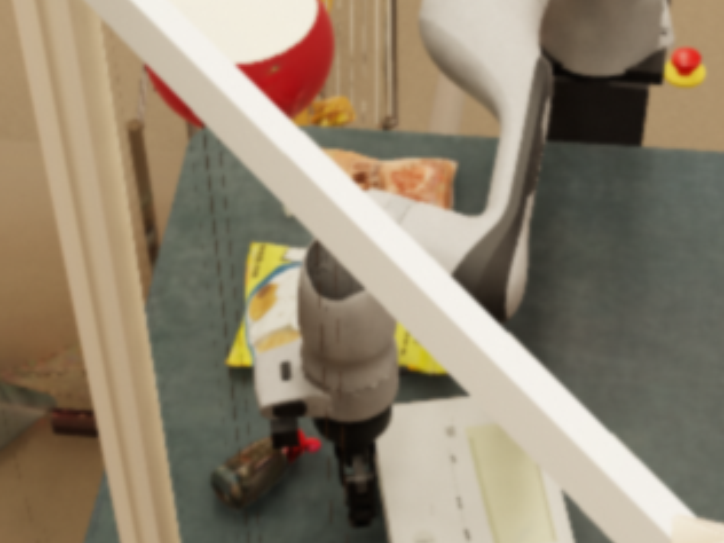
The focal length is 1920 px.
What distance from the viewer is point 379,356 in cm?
168.4

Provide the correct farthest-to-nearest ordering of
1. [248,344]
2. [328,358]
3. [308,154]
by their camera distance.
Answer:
[248,344] > [328,358] > [308,154]

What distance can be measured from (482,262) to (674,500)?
3.110 feet

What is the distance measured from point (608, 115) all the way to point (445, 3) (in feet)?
2.28

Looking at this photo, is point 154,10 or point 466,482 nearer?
point 154,10

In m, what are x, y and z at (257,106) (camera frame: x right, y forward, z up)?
(-0.047, 0.874, 0.075)

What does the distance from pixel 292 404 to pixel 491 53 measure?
36.1 centimetres

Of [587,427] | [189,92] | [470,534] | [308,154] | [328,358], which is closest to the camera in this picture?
[587,427]

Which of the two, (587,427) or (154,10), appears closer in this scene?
(587,427)

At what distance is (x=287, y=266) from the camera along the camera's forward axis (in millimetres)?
2116

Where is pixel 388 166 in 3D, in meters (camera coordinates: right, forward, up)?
(0.030, 2.237, 0.122)

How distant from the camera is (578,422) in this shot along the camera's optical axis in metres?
0.75

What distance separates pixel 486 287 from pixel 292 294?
45.7 centimetres

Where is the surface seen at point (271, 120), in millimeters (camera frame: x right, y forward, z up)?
(-41, 868, 68)

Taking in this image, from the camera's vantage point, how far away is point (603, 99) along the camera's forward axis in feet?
7.82

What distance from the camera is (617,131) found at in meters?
2.42

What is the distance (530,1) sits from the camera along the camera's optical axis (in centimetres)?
175.4

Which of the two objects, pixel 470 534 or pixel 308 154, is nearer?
pixel 308 154

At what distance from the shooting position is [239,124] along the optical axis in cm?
88.3

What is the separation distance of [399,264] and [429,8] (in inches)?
38.65

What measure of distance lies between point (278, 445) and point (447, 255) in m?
0.24

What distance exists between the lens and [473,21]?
1734 millimetres

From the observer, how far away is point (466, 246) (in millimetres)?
1679
